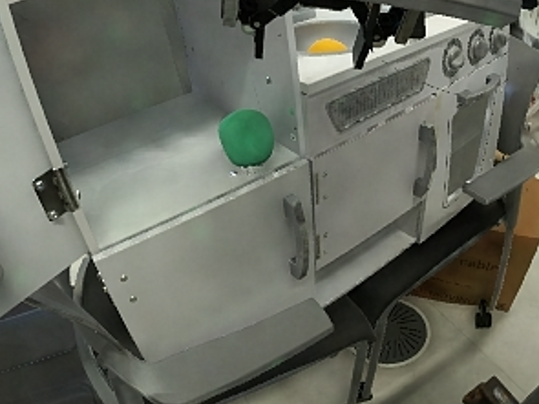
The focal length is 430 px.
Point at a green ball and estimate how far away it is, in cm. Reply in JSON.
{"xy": [245, 132], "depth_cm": 43.8}
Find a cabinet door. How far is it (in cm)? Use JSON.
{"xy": [371, 167], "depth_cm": 52.5}
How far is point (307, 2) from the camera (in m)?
0.28
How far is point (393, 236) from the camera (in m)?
0.70
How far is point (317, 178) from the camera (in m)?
0.48
